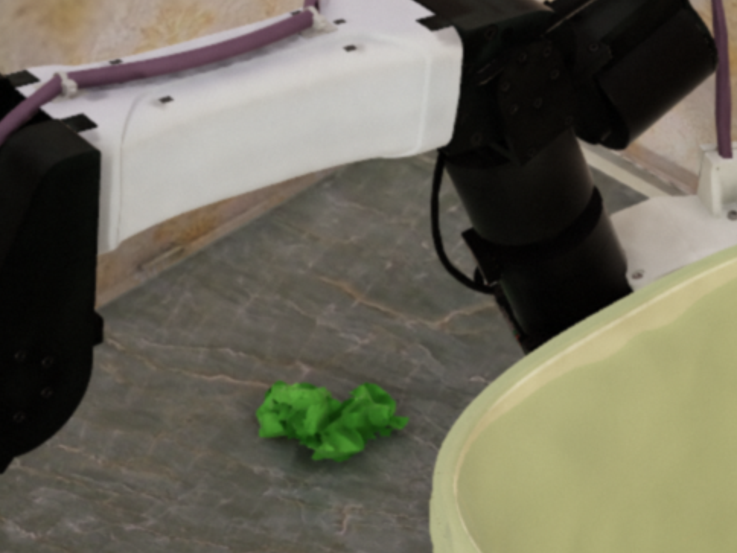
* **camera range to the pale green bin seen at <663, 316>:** 37 inches
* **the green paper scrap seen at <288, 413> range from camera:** 52 inches
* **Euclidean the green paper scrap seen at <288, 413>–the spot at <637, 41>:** 12 inches
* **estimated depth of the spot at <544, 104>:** 42 inches
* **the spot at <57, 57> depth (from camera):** 56 inches
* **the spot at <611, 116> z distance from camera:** 45 inches
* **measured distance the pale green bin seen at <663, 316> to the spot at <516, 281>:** 9 inches
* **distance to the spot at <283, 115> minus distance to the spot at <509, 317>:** -8 inches
